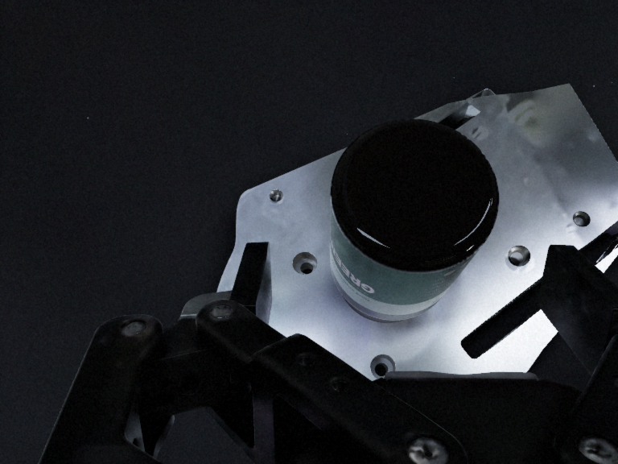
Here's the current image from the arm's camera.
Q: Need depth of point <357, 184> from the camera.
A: Around 7.9 inches
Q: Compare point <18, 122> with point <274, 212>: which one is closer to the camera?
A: Point <274, 212>
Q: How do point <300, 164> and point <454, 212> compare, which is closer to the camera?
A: Point <454, 212>
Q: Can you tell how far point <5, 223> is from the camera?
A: Around 13.8 inches
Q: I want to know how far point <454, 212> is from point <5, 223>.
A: Around 11.6 inches
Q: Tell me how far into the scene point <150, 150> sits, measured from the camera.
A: Around 14.5 inches
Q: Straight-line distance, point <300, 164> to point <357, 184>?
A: Around 6.4 inches
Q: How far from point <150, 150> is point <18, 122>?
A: Around 3.9 inches
